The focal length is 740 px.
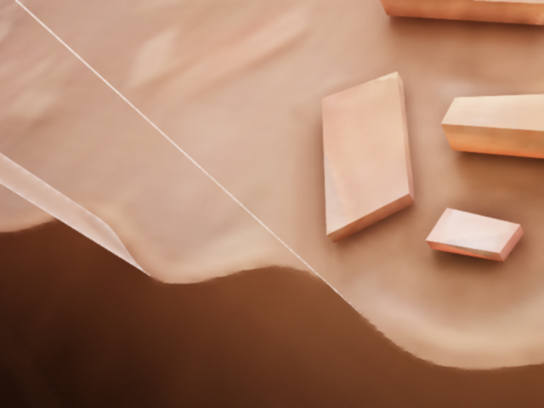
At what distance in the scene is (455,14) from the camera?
0.583ft

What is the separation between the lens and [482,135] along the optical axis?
0.503ft

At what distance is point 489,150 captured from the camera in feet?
0.52

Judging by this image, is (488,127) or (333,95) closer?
(488,127)

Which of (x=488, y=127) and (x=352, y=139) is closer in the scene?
(x=488, y=127)

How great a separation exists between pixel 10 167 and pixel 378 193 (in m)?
0.08

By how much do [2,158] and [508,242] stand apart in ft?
0.36

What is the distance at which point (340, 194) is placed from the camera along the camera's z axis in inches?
6.57

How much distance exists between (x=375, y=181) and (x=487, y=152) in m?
0.03

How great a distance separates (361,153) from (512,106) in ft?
0.12

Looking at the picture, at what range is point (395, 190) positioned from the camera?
16.1cm

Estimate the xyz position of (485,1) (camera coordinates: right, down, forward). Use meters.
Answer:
(0.049, -0.046, 0.169)

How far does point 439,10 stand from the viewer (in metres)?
0.18

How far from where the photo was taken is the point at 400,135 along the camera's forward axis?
166 millimetres

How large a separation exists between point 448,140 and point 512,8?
0.04 metres

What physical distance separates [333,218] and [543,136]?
1.86 inches

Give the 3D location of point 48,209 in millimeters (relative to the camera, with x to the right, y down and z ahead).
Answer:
(-49, 1, 164)

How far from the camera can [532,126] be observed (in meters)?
0.14

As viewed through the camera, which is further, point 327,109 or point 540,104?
point 327,109

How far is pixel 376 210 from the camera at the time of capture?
0.529 ft

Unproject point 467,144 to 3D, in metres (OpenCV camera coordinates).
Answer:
(0.042, -0.013, 0.159)
